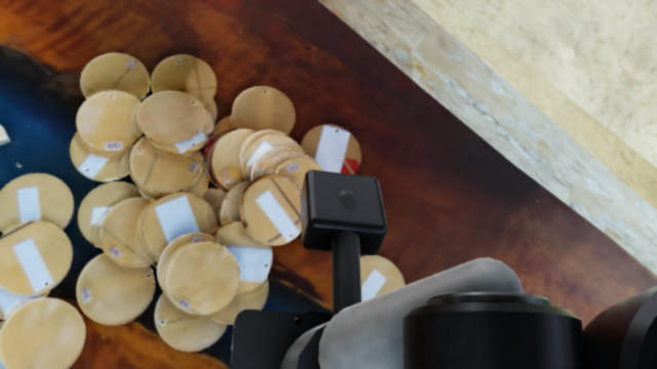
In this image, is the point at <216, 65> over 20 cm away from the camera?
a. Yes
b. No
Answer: a. Yes
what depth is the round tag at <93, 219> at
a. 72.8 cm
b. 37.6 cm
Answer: b. 37.6 cm
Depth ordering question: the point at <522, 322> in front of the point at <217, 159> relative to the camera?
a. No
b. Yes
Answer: b. Yes
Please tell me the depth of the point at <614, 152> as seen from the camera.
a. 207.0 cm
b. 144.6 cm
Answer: b. 144.6 cm
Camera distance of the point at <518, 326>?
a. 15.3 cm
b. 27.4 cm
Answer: a. 15.3 cm
